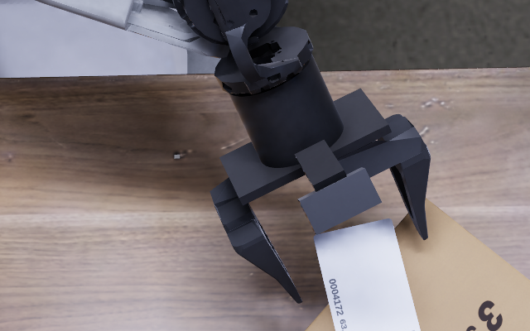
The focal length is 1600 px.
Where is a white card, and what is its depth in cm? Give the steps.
Position in the image: (368, 261)
Edges: (326, 292), (405, 273)
Size in the image = √((405 − 326)² + (292 − 273)²) = 81 px
Actual size ≈ 5.4 cm
Depth = focal length × actual size / size in the image = 1600 × 5.4 / 81 = 106.7 cm
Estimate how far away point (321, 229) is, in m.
0.917
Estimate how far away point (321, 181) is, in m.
0.921
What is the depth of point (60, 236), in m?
1.173
